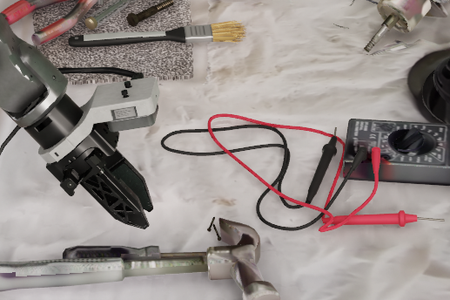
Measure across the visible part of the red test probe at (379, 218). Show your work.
Physical span ≈ 7.6 cm
Opposite edges: (350, 218), (433, 218)
Apparent span = 433 - 350 = 83 px
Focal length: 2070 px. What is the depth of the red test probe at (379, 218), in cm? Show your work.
Depth = focal length * physical span / apparent span = 2070 * 7.6 / 83 = 189.5 cm
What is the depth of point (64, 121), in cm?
182.9
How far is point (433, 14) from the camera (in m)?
2.193
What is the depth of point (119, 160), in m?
1.885
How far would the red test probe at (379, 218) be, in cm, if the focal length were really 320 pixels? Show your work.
Depth = focal length * physical span / apparent span = 320 * 7.6 / 83 = 29.3 cm
